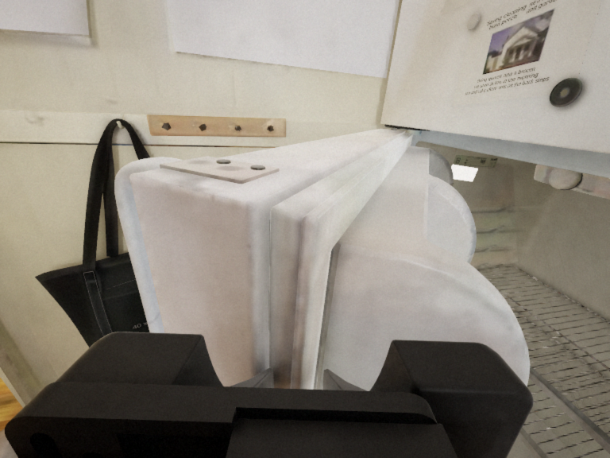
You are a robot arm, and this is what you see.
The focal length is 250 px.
[INFO] deeper of the magnet at (x=559, y=91) and the wire shelf at (x=580, y=415): The wire shelf
[INFO] the paper flyer at (x=523, y=50) depth (from camera): 331 millimetres
[INFO] the surface at (x=336, y=26) depth value: 598 millimetres
[INFO] depth of the surface at (x=94, y=180): 574 millimetres
